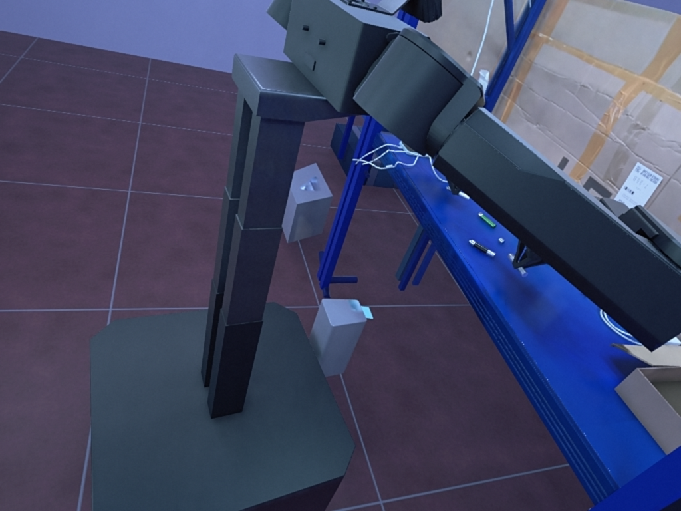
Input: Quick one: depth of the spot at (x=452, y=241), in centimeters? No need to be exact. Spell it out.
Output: ninety-nine centimetres
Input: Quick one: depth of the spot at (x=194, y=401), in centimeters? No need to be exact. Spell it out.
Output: one hundred twelve centimetres
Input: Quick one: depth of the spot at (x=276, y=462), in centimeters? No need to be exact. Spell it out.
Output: one hundred five centimetres
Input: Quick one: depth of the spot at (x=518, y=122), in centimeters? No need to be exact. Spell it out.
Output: one hundred thirty-six centimetres
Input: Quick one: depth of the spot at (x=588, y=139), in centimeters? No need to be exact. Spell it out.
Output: one hundred thirteen centimetres
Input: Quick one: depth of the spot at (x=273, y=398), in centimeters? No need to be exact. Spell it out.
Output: one hundred eighteen centimetres
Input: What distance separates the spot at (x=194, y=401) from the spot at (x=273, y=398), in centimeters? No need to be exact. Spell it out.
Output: twenty-one centimetres
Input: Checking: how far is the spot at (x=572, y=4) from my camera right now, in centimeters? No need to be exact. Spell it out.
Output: one hundred twenty centimetres
